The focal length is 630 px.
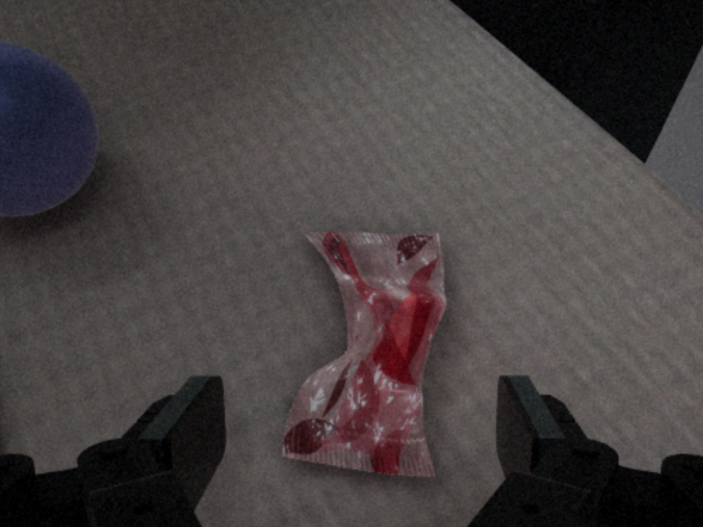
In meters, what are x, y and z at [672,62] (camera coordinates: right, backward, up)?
(0.225, -0.430, 0.141)

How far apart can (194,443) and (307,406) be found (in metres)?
0.066

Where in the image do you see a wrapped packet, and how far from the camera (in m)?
[343,408], 0.197 m

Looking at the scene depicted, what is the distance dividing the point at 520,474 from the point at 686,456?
37 mm

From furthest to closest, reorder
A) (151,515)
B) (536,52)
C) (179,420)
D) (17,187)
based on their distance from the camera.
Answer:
(536,52)
(17,187)
(179,420)
(151,515)

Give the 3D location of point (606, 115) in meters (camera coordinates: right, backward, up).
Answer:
(0.179, -0.432, 0.103)

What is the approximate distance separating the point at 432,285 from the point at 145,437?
0.409 feet

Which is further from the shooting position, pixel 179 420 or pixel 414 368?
pixel 414 368

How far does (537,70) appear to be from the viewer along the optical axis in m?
0.393

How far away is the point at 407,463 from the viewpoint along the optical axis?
7.52 inches

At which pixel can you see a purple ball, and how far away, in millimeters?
[40,135], 224 millimeters

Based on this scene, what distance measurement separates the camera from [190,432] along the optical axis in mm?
135

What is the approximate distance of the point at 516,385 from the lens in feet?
0.476

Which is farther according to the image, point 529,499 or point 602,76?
point 602,76

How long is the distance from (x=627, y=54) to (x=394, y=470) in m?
0.321

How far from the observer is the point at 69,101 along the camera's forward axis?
9.21 inches

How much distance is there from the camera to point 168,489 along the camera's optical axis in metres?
0.094

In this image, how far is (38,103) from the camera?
22.3 centimetres

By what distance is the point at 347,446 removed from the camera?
0.640 feet
